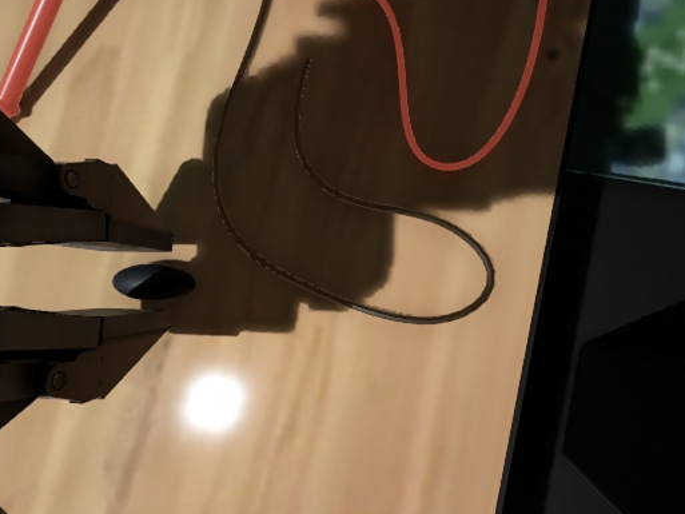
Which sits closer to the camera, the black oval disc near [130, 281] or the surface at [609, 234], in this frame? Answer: The black oval disc near [130, 281]
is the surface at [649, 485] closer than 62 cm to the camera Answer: Yes
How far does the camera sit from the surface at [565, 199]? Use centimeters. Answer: 57.6 cm
